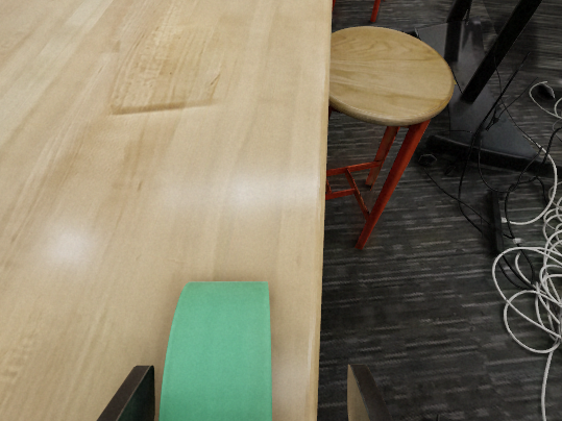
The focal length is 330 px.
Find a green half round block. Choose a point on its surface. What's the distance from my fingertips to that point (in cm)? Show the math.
Where the fingertips would meet: at (252, 378), depth ≈ 12.7 cm
Green half round block: at (211, 416), depth ≈ 10.7 cm
Ahead = object depth - fingertip depth = 10.7 - 12.7 = -2.0 cm
Right of the fingertips ≈ -1.2 cm
Down from the fingertips ≈ 0.0 cm
Straight-line distance = sqrt(ahead^2 + right^2 + down^2) = sqrt((-2.0)^2 + (-1.2)^2 + 0.0^2) = 2.3 cm
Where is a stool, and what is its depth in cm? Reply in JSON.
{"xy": [380, 83], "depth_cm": 72.7}
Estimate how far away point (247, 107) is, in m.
0.241
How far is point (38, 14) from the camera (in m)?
0.299
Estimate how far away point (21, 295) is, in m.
0.163
